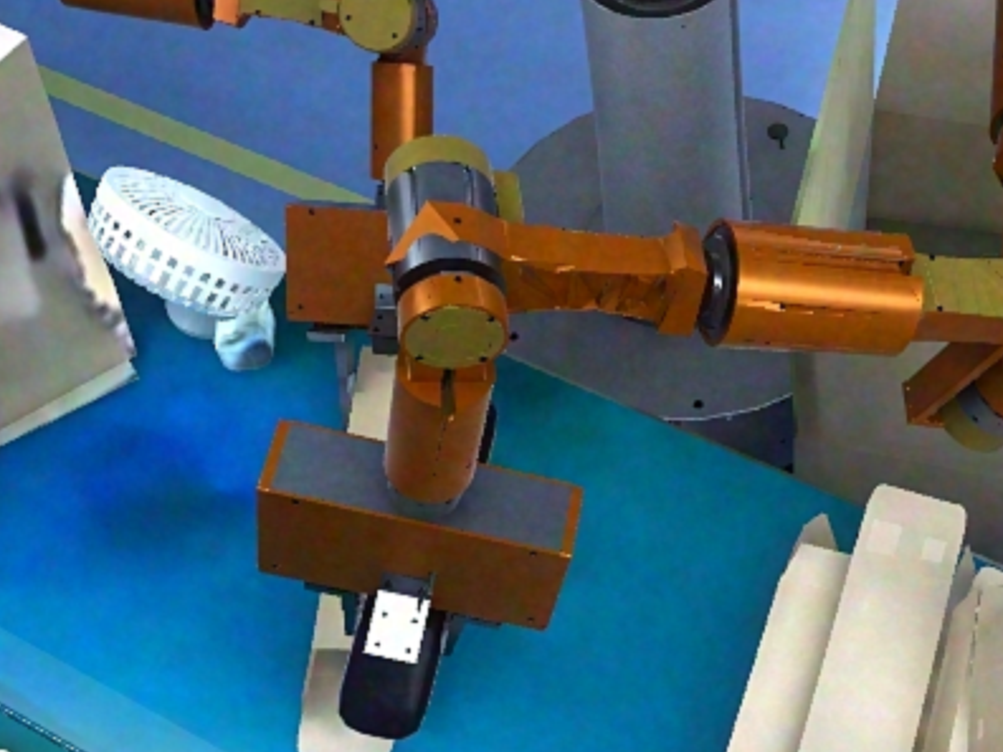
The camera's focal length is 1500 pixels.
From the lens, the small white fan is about 1133 mm away.
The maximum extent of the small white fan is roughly 167 mm.
